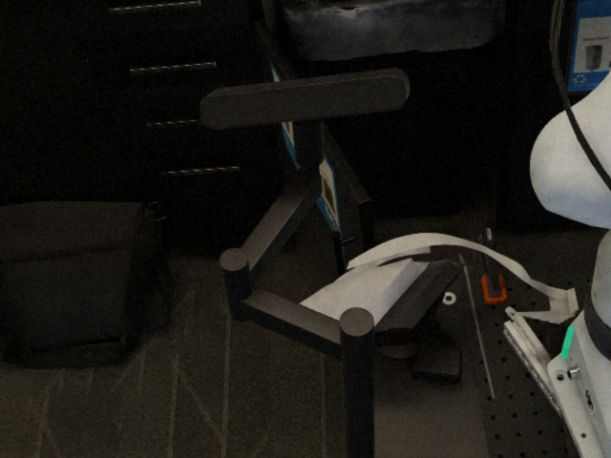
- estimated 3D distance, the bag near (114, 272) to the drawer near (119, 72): 0.5 m
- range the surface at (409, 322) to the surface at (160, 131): 1.0 m
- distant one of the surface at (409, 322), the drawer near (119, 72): The drawer near (119, 72)
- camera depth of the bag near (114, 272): 2.2 m
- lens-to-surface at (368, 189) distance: 2.3 m
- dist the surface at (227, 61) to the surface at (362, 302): 0.8 m
